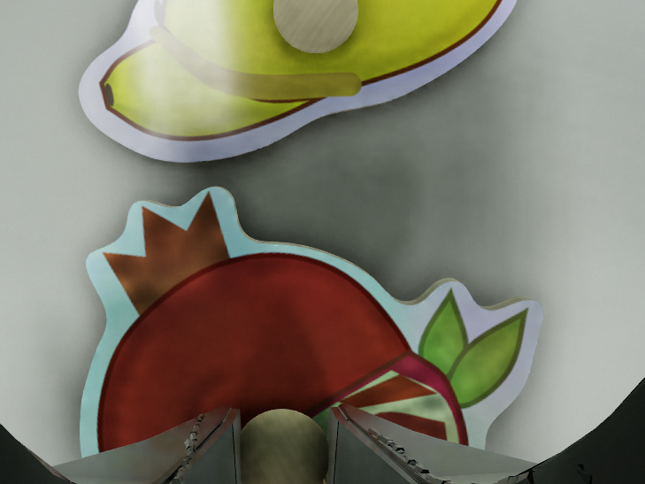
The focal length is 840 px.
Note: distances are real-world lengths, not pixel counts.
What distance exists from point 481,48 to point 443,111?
0.012 meters

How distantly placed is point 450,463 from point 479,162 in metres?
0.091

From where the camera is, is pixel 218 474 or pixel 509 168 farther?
pixel 509 168

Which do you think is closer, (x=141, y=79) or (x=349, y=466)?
(x=349, y=466)

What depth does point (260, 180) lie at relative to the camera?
5.62 inches

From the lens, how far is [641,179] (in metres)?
0.149

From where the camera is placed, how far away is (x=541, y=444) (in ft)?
0.495

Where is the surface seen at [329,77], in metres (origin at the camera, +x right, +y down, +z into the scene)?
(0.001, -0.027, 0.139)

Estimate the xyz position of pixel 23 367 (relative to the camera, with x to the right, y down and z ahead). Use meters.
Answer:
(-0.051, 0.021, 0.141)

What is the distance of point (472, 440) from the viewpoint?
12.3cm

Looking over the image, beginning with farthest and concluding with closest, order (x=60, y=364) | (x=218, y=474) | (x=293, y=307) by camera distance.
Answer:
(x=60, y=364) > (x=293, y=307) > (x=218, y=474)

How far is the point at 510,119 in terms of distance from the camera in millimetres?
146

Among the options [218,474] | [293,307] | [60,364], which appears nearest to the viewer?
[218,474]

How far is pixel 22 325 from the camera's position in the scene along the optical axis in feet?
0.461

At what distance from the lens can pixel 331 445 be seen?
10.7 cm

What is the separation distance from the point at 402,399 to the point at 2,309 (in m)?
0.069

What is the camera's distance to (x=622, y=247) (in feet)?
0.491

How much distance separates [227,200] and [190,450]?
5.4 cm

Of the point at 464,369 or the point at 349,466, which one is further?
the point at 464,369

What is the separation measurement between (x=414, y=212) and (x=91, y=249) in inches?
2.19

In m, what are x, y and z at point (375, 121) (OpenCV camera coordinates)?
(0.009, -0.020, 0.144)

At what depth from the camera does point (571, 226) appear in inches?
5.85

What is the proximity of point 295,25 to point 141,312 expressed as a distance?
0.161 ft
